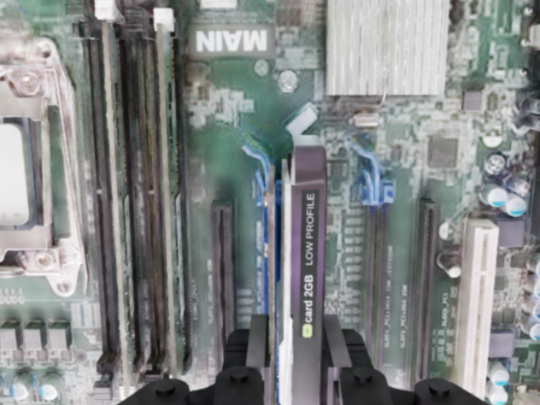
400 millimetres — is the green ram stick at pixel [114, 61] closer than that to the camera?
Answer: yes
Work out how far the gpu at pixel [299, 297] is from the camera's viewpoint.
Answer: ~162 millimetres
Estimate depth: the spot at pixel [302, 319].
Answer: ~163 millimetres
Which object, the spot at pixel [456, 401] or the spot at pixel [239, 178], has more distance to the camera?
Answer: the spot at pixel [239, 178]
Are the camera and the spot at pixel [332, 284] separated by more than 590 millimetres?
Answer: no
